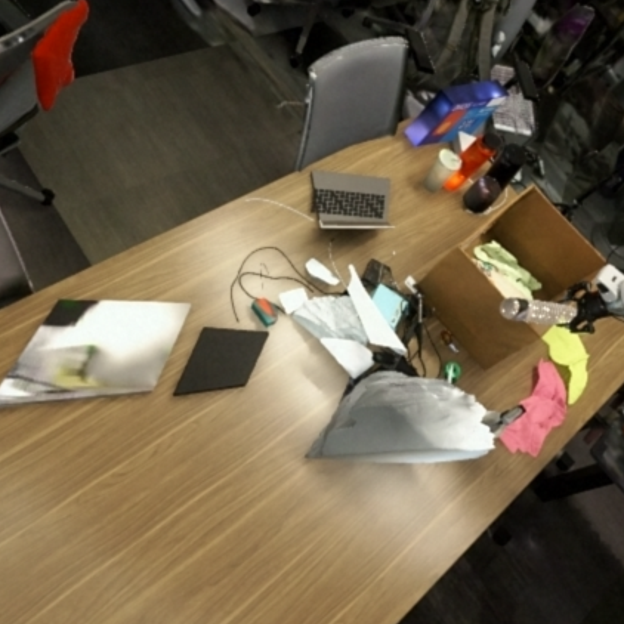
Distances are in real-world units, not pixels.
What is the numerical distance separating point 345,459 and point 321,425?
4.61 inches

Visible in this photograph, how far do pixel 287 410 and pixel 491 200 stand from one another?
112.5cm

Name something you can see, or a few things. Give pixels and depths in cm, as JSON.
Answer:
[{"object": "crumpled plastic bag", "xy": [438, 422], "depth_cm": 161.9}, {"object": "flat black slab", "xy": [235, 351], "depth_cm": 174.9}, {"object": "silvery-white slab", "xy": [73, 367], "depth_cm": 154.7}, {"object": "pink cloth", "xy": [522, 438], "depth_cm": 200.6}, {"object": "clear plastic water bottle", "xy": [525, 306], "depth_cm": 174.2}, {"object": "laptop", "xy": [336, 190], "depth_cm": 216.8}]

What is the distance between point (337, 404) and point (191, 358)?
0.441m

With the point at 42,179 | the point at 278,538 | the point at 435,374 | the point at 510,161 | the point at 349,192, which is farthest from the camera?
the point at 42,179

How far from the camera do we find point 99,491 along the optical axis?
1.464 meters

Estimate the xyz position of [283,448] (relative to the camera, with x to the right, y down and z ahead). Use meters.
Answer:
(-0.078, 0.368, 1.696)

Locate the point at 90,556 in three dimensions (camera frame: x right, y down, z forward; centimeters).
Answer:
(-50.3, 55.7, 139.3)

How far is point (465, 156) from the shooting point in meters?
2.288

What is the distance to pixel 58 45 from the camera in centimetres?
171.8

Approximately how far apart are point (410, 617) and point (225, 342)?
4.397ft

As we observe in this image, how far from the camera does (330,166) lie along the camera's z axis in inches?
87.82

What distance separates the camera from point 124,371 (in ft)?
5.229

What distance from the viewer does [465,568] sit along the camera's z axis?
2.507 meters

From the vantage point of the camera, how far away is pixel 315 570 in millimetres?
1582

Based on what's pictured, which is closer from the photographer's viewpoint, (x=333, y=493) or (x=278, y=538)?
(x=278, y=538)

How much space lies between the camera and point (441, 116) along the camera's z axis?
230.6cm

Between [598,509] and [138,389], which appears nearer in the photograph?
[138,389]
